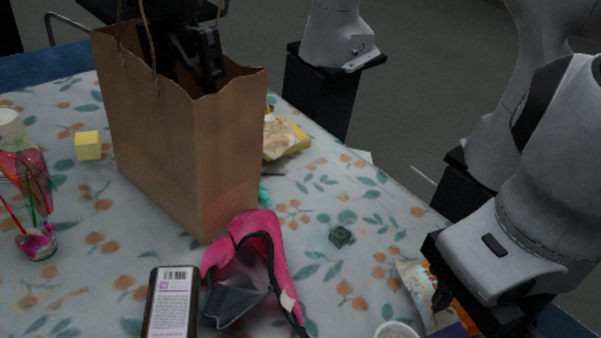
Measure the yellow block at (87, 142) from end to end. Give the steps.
Actual span ≈ 4.6 cm
Edge pixels: (87, 131), (87, 159)
Span in pixels = 159 − 131 = 28 px
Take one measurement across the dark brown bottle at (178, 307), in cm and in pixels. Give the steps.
Actual span ≈ 6.1 cm
Edge pixels: (145, 306), (199, 308)
Span in pixels = √((199 − 145)² + (308 − 306)²) = 54 px
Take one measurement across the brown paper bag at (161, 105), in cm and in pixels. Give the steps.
Actual span ≈ 27.2 cm
Edge pixels: (93, 58), (260, 174)
Span in pixels = √((260 − 93)² + (174 − 58)²) = 203 px
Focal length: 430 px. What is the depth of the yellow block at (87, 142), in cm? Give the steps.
Depth = focal length × actual span ÷ span in pixels = 430 × 4.6 ÷ 28 = 70.6 cm
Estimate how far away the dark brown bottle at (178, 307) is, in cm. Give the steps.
Depth = focal length × actual span ÷ span in pixels = 430 × 6.1 ÷ 54 = 48.6 cm
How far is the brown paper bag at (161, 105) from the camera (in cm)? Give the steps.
Depth = focal length × actual span ÷ span in pixels = 430 × 27.2 ÷ 203 = 57.6 cm
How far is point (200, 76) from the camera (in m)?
0.50
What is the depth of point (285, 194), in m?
0.71
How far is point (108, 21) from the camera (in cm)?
165.8
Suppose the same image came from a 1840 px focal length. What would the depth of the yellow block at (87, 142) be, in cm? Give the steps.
Depth = focal length × actual span ÷ span in pixels = 1840 × 4.6 ÷ 28 = 302.3 cm
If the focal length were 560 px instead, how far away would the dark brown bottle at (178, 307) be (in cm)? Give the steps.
Depth = focal length × actual span ÷ span in pixels = 560 × 6.1 ÷ 54 = 63.3 cm
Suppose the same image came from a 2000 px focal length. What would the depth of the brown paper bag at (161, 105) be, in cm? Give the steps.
Depth = focal length × actual span ÷ span in pixels = 2000 × 27.2 ÷ 203 = 268.0 cm
